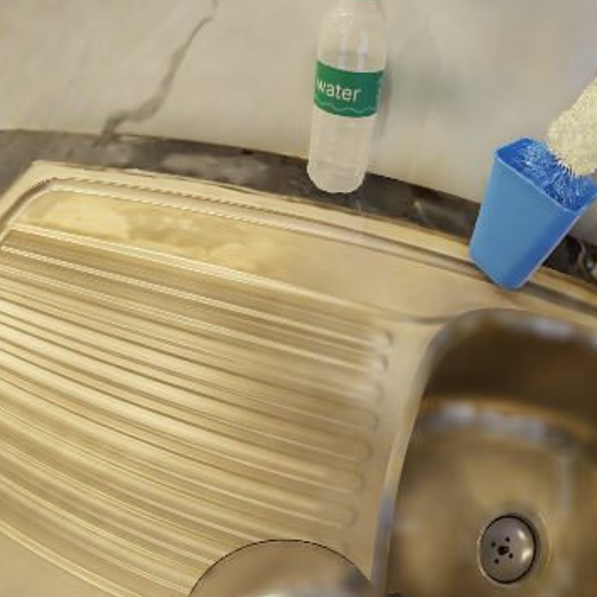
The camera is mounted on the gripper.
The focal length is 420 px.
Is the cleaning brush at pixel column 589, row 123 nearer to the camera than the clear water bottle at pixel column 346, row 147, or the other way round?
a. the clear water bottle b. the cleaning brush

b. the cleaning brush

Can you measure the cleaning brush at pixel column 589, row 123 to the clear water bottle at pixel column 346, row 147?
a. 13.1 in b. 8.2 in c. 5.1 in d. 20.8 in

b. 8.2 in

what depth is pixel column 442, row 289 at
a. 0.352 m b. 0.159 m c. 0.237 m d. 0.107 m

a. 0.352 m

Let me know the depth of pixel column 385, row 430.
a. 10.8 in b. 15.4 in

a. 10.8 in

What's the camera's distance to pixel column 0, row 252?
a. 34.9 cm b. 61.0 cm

a. 34.9 cm

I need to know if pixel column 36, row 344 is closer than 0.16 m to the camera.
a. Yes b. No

b. No

